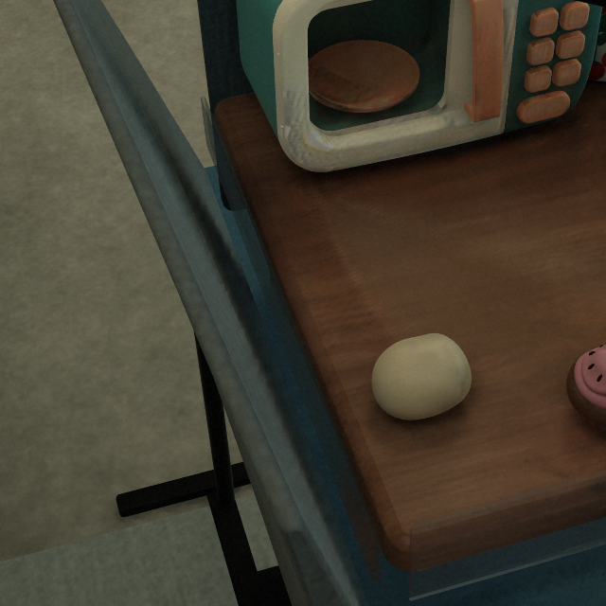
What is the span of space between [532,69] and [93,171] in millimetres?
1163

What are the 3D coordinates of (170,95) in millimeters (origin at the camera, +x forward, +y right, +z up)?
(1974, -216, 339)

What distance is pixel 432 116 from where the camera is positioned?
2.607 ft

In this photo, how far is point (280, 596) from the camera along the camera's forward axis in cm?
132.5

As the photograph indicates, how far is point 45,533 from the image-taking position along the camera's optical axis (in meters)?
1.403

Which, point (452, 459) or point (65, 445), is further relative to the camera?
point (65, 445)

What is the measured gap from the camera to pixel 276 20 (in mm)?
708

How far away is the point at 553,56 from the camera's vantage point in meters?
0.785

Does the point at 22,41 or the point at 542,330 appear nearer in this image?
the point at 542,330

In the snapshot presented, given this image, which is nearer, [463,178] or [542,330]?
[542,330]

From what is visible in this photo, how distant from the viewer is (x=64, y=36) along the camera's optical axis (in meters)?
2.104

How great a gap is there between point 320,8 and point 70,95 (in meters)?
1.350

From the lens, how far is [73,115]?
1949 mm

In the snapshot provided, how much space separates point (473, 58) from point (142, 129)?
0.209 m

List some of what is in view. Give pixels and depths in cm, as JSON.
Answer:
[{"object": "cream coloured toy food", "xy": [435, 371], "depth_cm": 64.1}]

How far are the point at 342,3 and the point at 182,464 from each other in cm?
85.7

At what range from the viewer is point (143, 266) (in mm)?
1701

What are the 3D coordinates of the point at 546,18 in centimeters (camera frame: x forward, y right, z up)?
(75.5, 15.2, 17.7)
